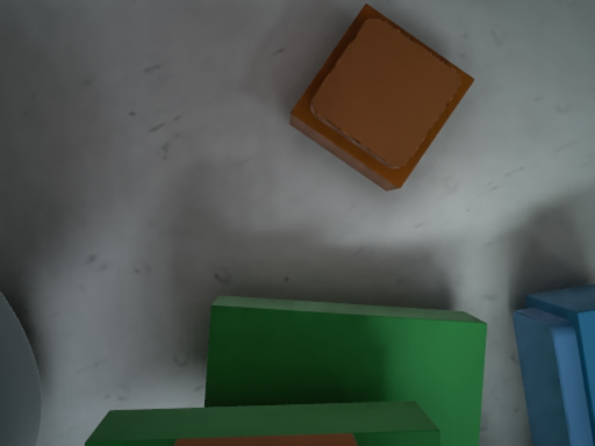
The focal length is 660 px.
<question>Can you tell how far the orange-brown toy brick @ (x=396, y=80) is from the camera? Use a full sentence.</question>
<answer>The orange-brown toy brick @ (x=396, y=80) has a depth from the camera of 0.152 meters.</answer>
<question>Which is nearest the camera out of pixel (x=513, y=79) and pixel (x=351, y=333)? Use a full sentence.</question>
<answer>In this photo, of pixel (x=513, y=79) and pixel (x=351, y=333), the one closer to the camera is pixel (x=351, y=333).</answer>
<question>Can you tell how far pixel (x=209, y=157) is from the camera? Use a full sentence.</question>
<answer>The depth of pixel (x=209, y=157) is 0.175 meters.</answer>
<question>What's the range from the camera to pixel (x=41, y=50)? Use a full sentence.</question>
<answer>Pixel (x=41, y=50) lies at roughly 0.174 meters from the camera.</answer>
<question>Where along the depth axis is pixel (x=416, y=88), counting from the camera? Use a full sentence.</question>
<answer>In this image, the depth of pixel (x=416, y=88) is roughly 0.152 meters.</answer>
